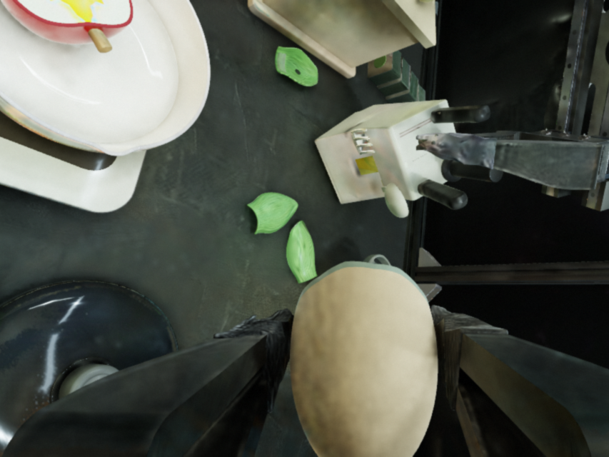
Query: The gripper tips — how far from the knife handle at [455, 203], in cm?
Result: about 20.1 centimetres
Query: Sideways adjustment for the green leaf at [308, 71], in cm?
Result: 5.0 centimetres left
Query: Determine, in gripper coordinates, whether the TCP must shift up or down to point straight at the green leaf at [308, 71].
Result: up
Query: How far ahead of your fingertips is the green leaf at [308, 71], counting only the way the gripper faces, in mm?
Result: about 327 millimetres
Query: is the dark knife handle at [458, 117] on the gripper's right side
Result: yes
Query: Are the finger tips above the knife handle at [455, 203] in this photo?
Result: no
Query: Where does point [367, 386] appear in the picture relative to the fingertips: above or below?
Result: below
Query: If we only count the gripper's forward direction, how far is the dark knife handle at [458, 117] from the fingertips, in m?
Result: about 0.217 metres
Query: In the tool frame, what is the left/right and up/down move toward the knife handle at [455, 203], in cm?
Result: 7.5 centimetres right, 1.8 centimetres down
